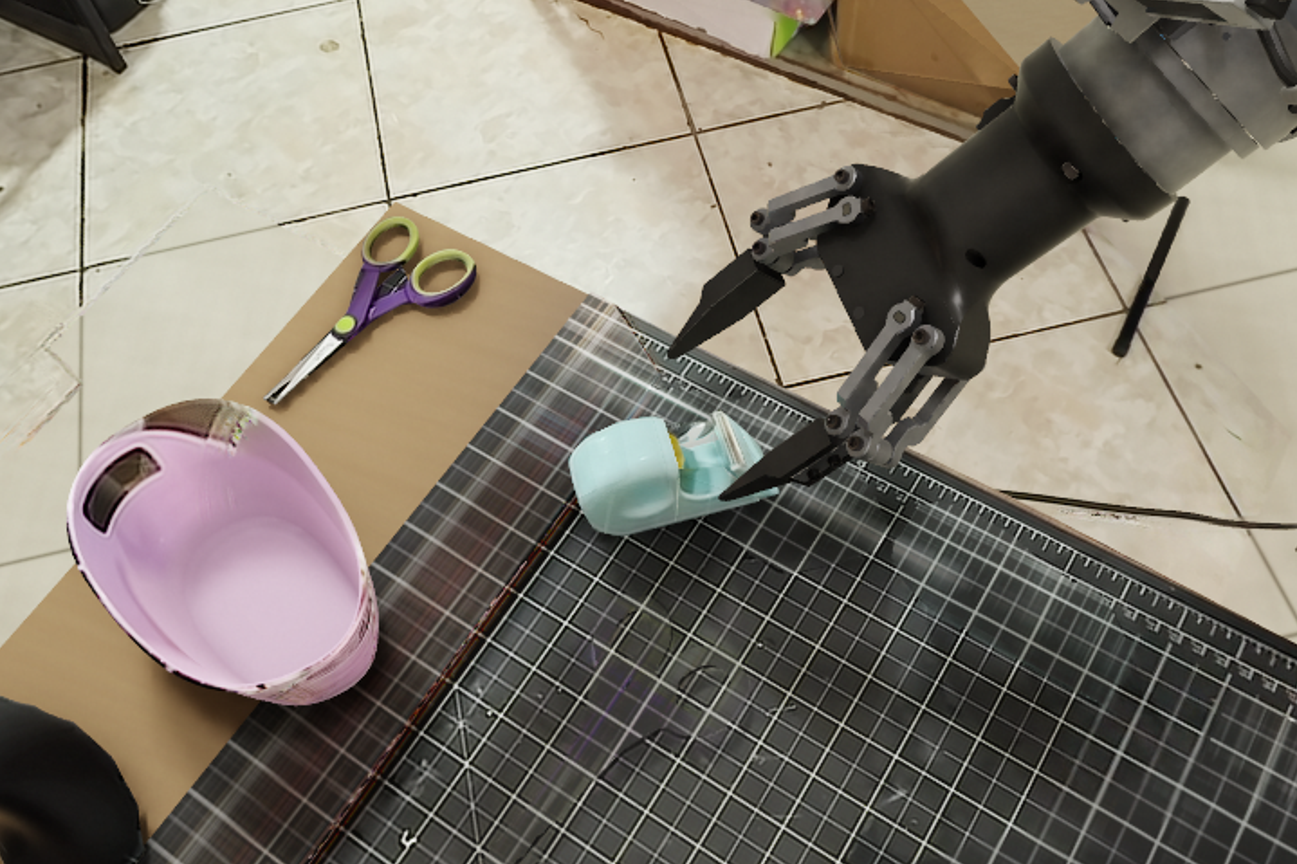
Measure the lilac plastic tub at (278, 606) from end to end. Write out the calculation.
True size ≈ 15.0 cm
Endpoints: (133, 422), (319, 701)
Size in the image = √((319 − 133)² + (701 − 422)²) = 335 px
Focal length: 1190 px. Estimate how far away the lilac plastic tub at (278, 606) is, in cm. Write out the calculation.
Distance = focal length × true size / size in the image = 1190 × 15.0 / 335 = 53.3 cm
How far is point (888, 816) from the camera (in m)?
0.486
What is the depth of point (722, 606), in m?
0.536
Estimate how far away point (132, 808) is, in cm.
50.0
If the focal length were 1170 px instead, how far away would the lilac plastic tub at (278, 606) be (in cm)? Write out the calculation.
Distance = focal length × true size / size in the image = 1170 × 15.0 / 335 = 52.4 cm
